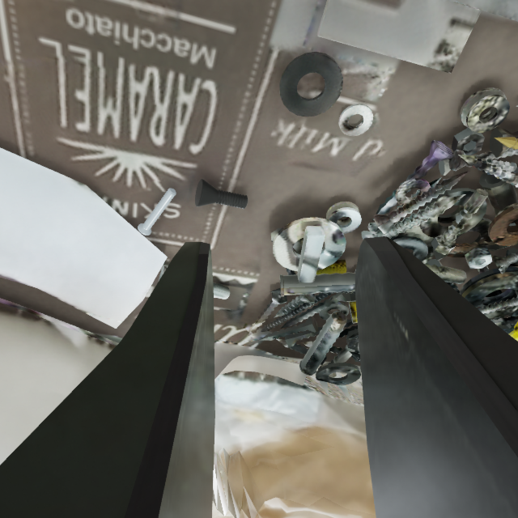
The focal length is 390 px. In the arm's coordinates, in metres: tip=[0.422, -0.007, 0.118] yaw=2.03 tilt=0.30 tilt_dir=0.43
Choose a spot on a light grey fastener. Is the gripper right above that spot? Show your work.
Light grey fastener: pixel (164, 202)
Where the gripper would land: (271, 144)
Gap right in the picture ≈ -0.034 m
Gap up in the picture ≈ -0.019 m
Picture right, in the arm's axes = (cos(yaw), sin(yaw)) = (cos(2.03), sin(2.03)) = (-0.443, 0.896)
Picture up, in the arm's axes = (-sin(yaw), cos(yaw)) = (-0.896, -0.443)
Move = gap right × picture right + gap up × picture up = -0.034 × (-0.443, 0.896) + (-0.019) × (-0.896, -0.443) = (0.032, -0.022) m
Target = tip + move = (0.422, -0.007) + (0.032, -0.022) = (0.454, -0.029) m
Distance to move = √(0.032² + (-0.022)²) = 0.039 m
Lined up (within 0.02 m)? 0.039 ≥ 0.02, so no
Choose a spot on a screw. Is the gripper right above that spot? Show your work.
Screw: pixel (444, 205)
Where the gripper would land: (271, 144)
Gap right in the picture ≈ 0.052 m
Gap up in the picture ≈ -0.014 m
Picture right, in the arm's axes = (cos(yaw), sin(yaw)) = (cos(2.03), sin(2.03)) = (-0.443, 0.896)
Picture up, in the arm's axes = (-sin(yaw), cos(yaw)) = (-0.896, -0.443)
Move = gap right × picture right + gap up × picture up = 0.052 × (-0.443, 0.896) + (-0.014) × (-0.896, -0.443) = (-0.010, 0.053) m
Target = tip + move = (0.422, -0.007) + (-0.010, 0.053) = (0.412, 0.046) m
Distance to move = √((-0.010)² + 0.053²) = 0.054 m
Lined up (within 0.02 m)? 0.054 ≥ 0.02, so no
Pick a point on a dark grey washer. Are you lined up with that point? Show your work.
Dark grey washer: pixel (324, 99)
Where the gripper would land: (271, 144)
Gap right in the picture ≈ 0.012 m
Gap up in the picture ≈ 0.015 m
Picture right, in the arm's axes = (cos(yaw), sin(yaw)) = (cos(2.03), sin(2.03)) = (-0.443, 0.896)
Picture up, in the arm's axes = (-sin(yaw), cos(yaw)) = (-0.896, -0.443)
Move = gap right × picture right + gap up × picture up = 0.012 × (-0.443, 0.896) + 0.015 × (-0.896, -0.443) = (-0.019, 0.004) m
Target = tip + move = (0.422, -0.007) + (-0.019, 0.004) = (0.403, -0.003) m
Distance to move = √((-0.019)² + 0.004²) = 0.019 m
Lined up (within 0.02 m)? 0.019 < 0.02, so yes
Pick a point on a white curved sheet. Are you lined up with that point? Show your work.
White curved sheet: pixel (25, 226)
Where the gripper would land: (271, 144)
Gap right in the picture ≈ -0.083 m
Gap up in the picture ≈ -0.030 m
Picture right, in the arm's axes = (cos(yaw), sin(yaw)) = (cos(2.03), sin(2.03)) = (-0.443, 0.896)
Picture up, in the arm's axes = (-sin(yaw), cos(yaw)) = (-0.896, -0.443)
Move = gap right × picture right + gap up × picture up = -0.083 × (-0.443, 0.896) + (-0.030) × (-0.896, -0.443) = (0.064, -0.061) m
Target = tip + move = (0.422, -0.007) + (0.064, -0.061) = (0.486, -0.068) m
Distance to move = √(0.064² + (-0.061)²) = 0.088 m
Lined up (within 0.02 m)? 0.088 ≥ 0.02, so no
